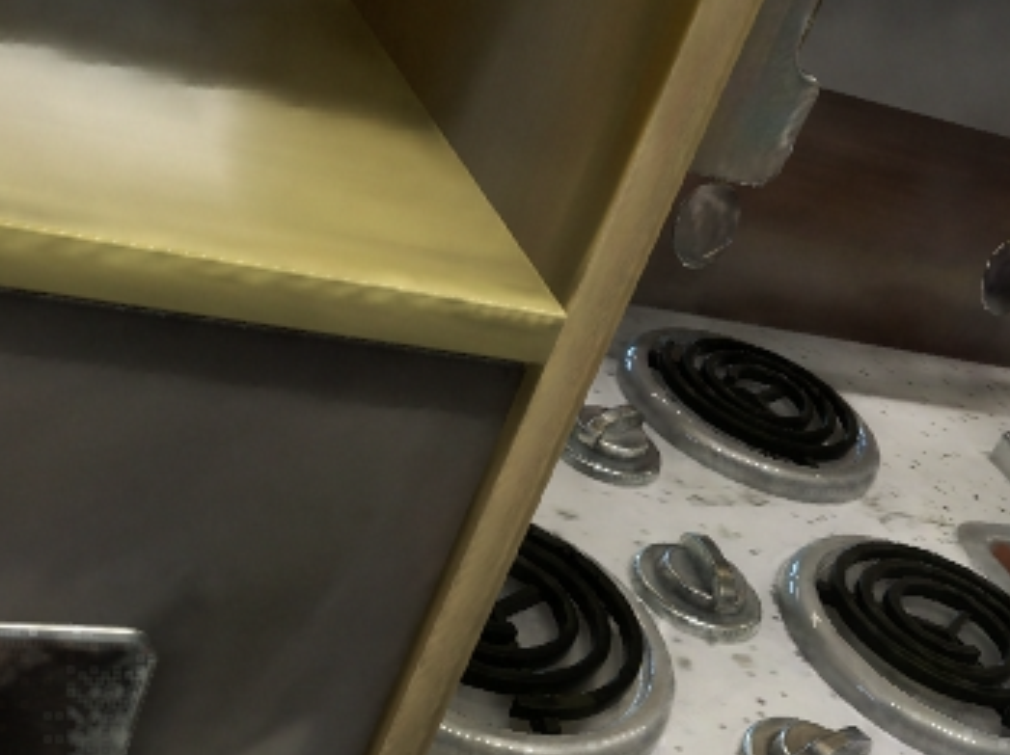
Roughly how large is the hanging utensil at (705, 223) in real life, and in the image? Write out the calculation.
True size ~ 4.1 cm
Edges: (676, 254), (736, 193)
Apparent size = sqrt((736 - 676)**2 + (254 - 193)**2) = 86 px
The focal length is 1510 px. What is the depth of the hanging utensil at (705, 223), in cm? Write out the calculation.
Depth = focal length * true size / apparent size = 1510 * 4.1 / 86 = 72.0 cm
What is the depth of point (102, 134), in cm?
29.5
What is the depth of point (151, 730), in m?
0.332
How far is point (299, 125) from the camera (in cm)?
33.6
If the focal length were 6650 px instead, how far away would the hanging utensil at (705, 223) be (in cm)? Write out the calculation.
Depth = focal length * true size / apparent size = 6650 * 4.1 / 86 = 317.0 cm
